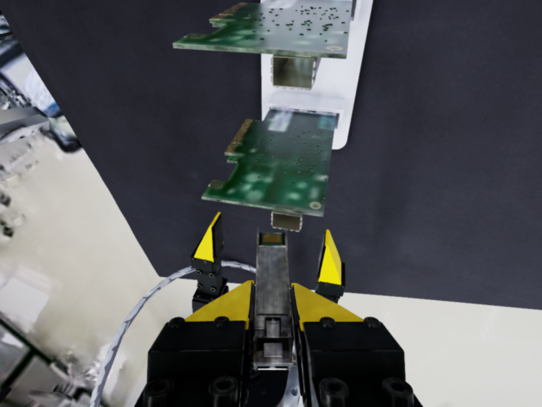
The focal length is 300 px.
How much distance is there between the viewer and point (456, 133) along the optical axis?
25.8cm

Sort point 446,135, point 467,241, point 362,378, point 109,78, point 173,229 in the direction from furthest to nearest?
1. point 173,229
2. point 467,241
3. point 109,78
4. point 446,135
5. point 362,378

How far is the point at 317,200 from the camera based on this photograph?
0.157 meters

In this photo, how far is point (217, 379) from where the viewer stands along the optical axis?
0.199 feet

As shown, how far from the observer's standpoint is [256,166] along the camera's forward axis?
180 millimetres

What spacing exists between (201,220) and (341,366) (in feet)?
1.133

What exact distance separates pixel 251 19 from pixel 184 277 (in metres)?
0.421

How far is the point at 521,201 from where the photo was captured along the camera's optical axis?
0.284 metres

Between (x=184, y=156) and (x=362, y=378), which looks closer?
(x=362, y=378)

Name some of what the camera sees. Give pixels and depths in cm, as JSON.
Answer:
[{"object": "network port card", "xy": [295, 20], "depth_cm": 14.4}]

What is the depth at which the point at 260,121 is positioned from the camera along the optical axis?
0.227m

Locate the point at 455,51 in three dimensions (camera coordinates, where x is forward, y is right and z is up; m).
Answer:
(0.222, 0.134, 0.111)

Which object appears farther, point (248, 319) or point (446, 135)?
point (446, 135)

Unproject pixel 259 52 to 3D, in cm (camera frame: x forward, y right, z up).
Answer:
(10.8, -0.4, 5.3)

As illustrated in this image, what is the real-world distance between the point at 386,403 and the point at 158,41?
0.972 ft

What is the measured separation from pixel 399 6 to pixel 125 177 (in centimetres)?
33.3

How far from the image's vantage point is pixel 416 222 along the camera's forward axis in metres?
0.324

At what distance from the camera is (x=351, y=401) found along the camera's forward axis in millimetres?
60
